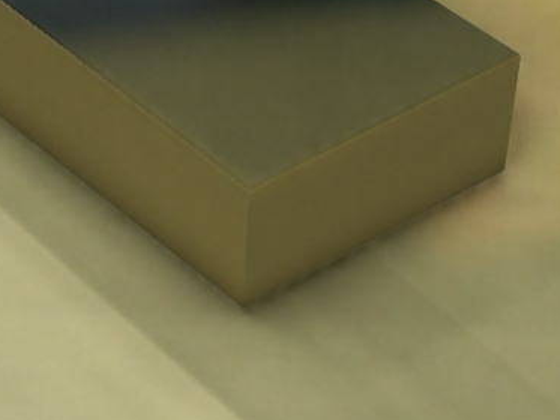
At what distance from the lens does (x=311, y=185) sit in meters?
0.338

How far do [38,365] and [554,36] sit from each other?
0.271ft

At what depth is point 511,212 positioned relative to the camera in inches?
14.11

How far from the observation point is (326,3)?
1.155 feet

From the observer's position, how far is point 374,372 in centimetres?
34.0

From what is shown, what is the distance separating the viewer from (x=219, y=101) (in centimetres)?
34.0

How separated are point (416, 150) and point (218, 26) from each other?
26 mm

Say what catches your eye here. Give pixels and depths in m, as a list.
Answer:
- long rectangular bar (179, 74): 0.343 m

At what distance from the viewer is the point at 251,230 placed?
33.6cm

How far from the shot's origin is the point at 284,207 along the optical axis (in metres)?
0.338

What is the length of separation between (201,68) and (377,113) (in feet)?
0.067

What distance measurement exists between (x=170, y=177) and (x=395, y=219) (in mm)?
28

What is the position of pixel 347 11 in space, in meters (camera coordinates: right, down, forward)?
(0.008, -0.023, 0.351)

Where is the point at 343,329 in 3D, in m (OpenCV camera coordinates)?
(0.007, 0.013, 0.344)

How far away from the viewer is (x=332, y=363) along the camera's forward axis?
0.341 m
